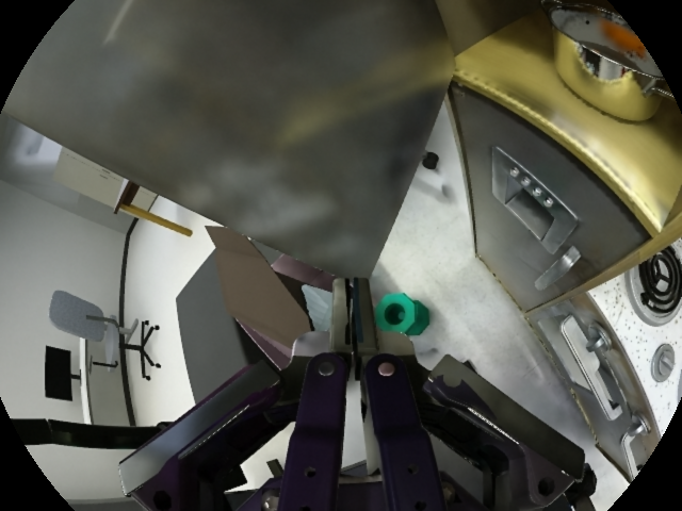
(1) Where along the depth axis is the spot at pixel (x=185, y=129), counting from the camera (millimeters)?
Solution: 60 millimeters
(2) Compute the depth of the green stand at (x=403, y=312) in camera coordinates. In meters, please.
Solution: 0.77 meters
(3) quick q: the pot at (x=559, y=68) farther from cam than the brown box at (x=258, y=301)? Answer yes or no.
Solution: no
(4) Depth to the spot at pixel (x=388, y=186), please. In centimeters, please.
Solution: 16 centimeters
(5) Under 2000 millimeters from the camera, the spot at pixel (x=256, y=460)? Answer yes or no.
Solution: yes
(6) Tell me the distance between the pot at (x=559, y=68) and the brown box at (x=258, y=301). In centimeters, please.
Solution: 62 centimeters
